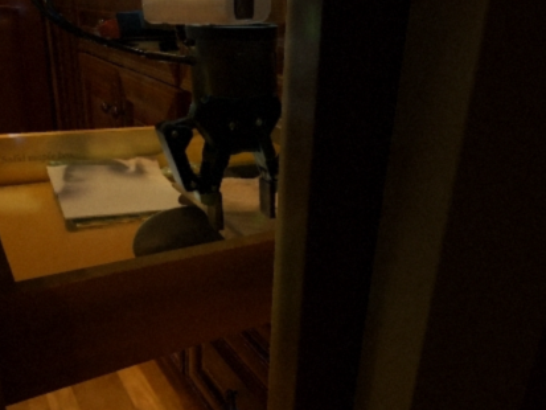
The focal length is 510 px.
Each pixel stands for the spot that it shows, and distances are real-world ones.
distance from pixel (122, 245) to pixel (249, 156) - 37.8 cm.
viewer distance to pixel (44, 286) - 35.9 cm.
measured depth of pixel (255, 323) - 46.8 cm.
